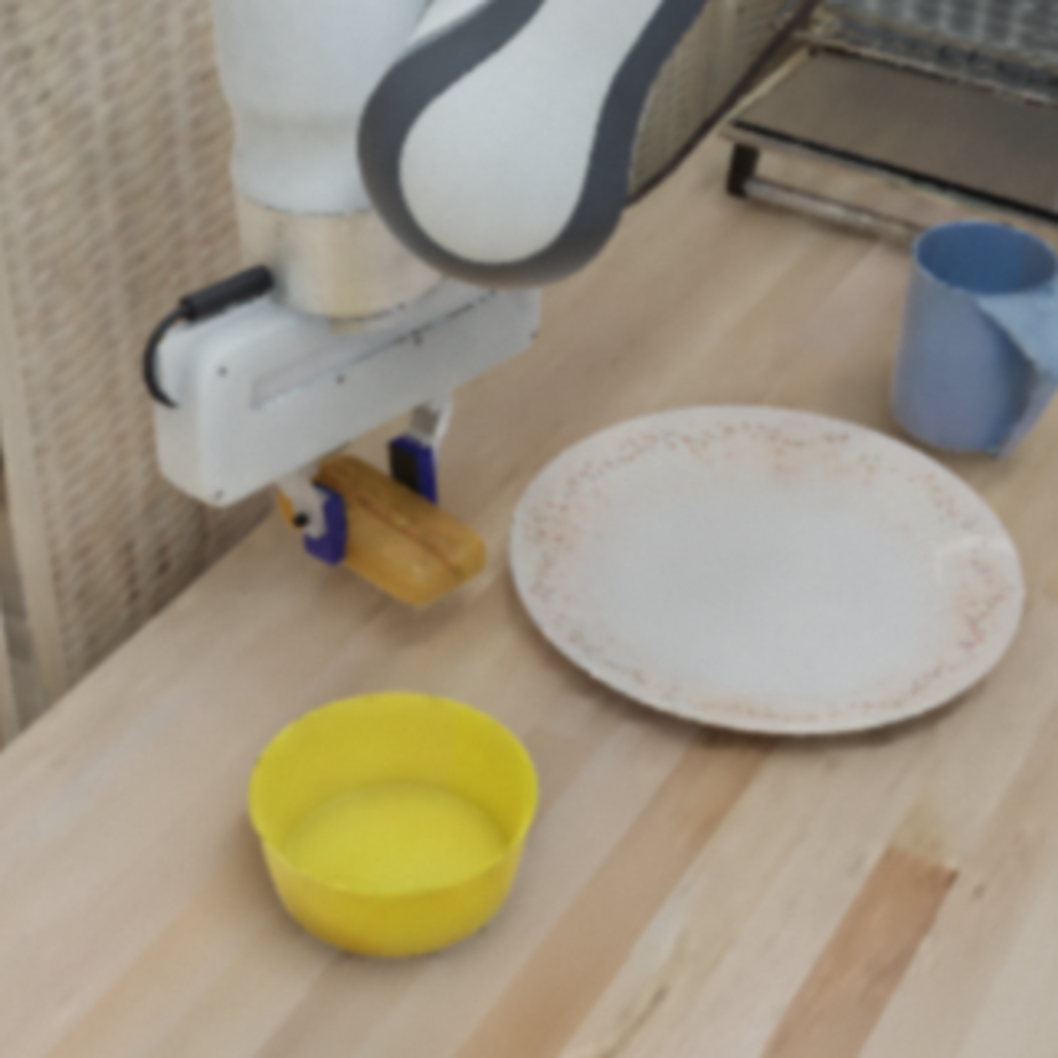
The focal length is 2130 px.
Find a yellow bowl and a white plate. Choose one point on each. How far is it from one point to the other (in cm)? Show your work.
Yellow bowl: pixel (427, 869), depth ≈ 90.0 cm
White plate: pixel (866, 594), depth ≈ 105.8 cm
Difference across the image ≈ 23.5 cm
Depth difference = 105.8 - 90.0 = 15.8 cm
Total distance = sqrt(difference across the image^2 + depth difference^2) = sqrt(23.5^2 + 15.8^2) = 28.3 cm
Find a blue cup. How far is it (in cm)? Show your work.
Position in the image: (961, 378)
Edge pixels: (968, 452), (1001, 223)
Apparent size = sqrt((1001 - 968)^2 + (452 - 223)^2) = 231 px
Physical size ≈ 12.5 cm
Distance from the camera = focal length * physical size / apparent size = 2130 * 12.5 / 231 = 115.3 cm
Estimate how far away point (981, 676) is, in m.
0.989
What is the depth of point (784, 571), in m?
1.068
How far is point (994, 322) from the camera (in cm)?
110.2
